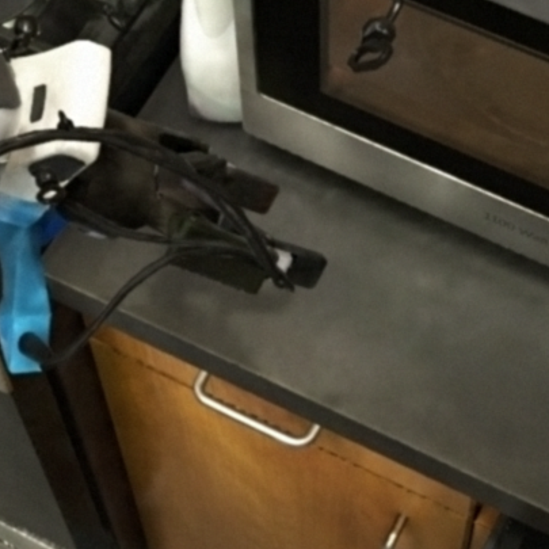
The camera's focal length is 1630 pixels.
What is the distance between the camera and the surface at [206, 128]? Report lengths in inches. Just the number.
48.9
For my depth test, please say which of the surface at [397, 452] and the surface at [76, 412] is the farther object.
surface at [76, 412]
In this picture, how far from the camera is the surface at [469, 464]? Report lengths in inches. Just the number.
43.3
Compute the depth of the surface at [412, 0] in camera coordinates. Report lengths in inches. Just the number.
38.7
